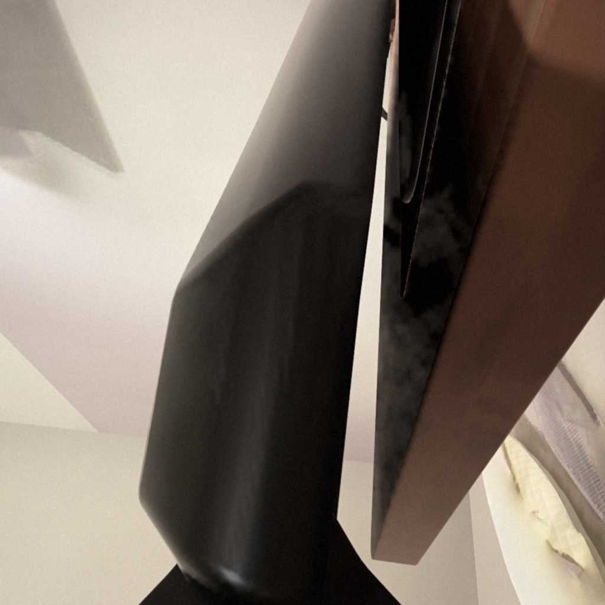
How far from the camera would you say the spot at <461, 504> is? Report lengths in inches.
Approximately 64.1in.
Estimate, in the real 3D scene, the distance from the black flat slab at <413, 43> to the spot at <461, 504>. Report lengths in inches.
Approximately 69.5in.
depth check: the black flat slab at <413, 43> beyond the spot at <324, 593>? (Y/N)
Y.
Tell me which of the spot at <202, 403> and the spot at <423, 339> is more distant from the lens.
The spot at <423, 339>.
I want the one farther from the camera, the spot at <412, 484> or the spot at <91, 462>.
The spot at <91, 462>.
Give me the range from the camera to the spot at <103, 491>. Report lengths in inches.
Approximately 67.5in.
